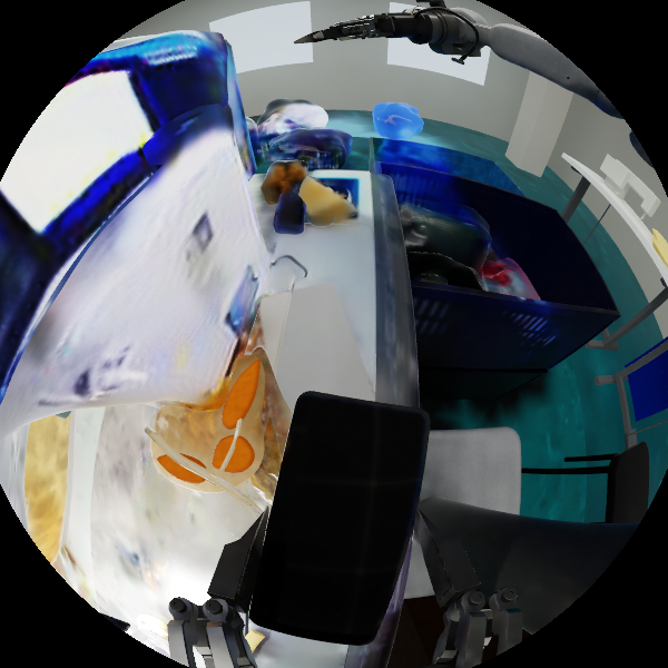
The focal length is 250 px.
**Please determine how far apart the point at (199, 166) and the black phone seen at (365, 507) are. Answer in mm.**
Roughly 189 mm.

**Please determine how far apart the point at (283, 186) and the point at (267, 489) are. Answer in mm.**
Roughly 340 mm.

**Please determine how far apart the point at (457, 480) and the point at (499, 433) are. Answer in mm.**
Roughly 180 mm.

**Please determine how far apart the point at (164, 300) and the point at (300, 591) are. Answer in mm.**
Roughly 164 mm.

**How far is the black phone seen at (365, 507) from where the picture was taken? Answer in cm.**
Roughly 10.0 cm.

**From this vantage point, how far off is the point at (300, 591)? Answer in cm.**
Roughly 7.8 cm.

